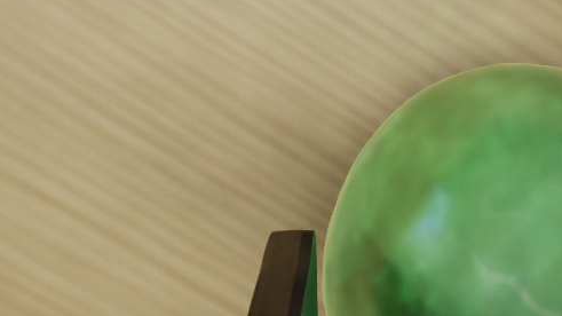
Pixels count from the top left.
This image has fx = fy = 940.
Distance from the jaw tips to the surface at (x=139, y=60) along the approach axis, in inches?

Approximately 1.9 in.

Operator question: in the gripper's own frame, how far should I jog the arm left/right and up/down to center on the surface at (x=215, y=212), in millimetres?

Go 69 mm left and 12 mm down.

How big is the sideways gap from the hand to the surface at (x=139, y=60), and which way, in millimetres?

Approximately 84 mm left.

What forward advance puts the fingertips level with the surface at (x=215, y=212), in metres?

0.048 m along the approach axis.

